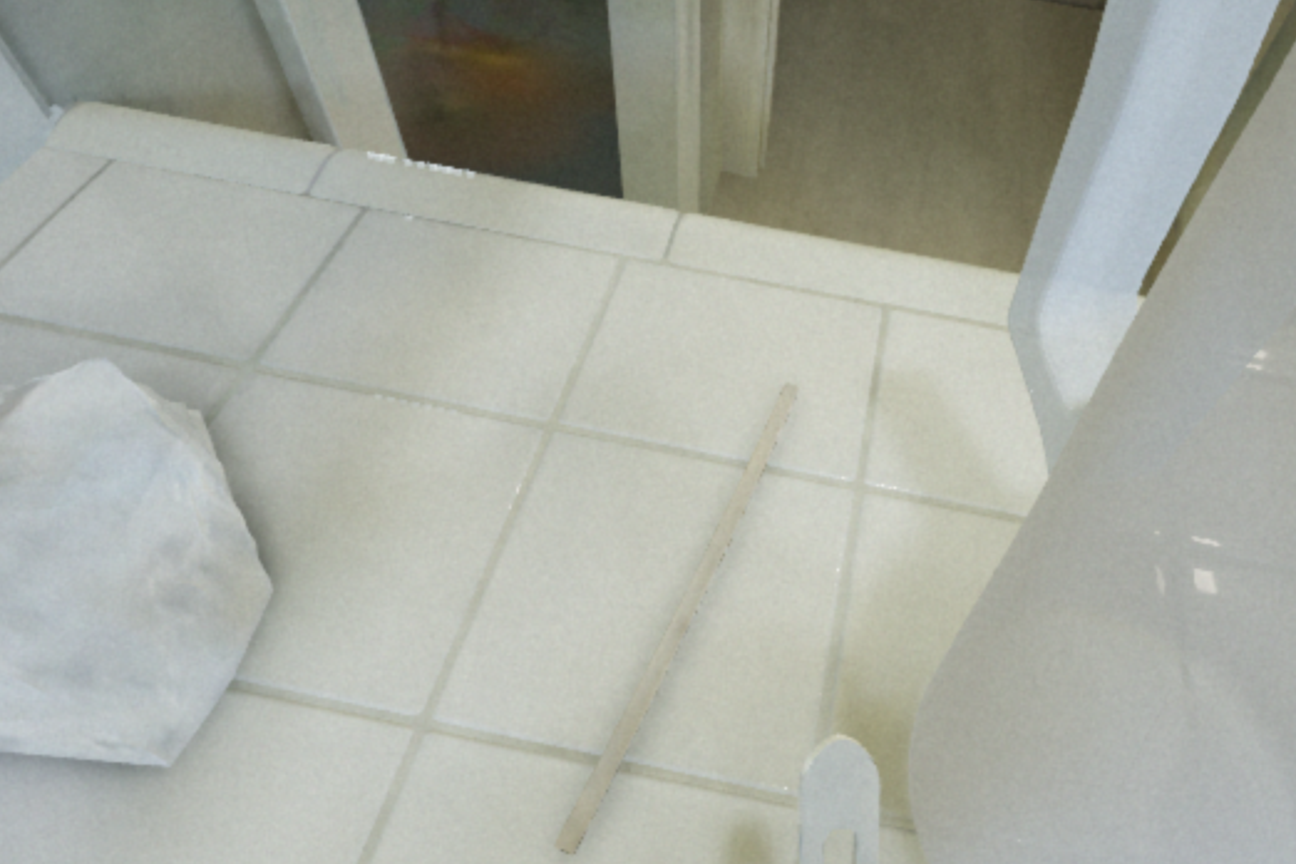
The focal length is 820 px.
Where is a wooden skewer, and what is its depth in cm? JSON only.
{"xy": [661, 654], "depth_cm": 24.5}
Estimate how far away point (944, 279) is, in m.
0.35
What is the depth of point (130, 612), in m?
0.22
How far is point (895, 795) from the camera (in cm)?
23.2
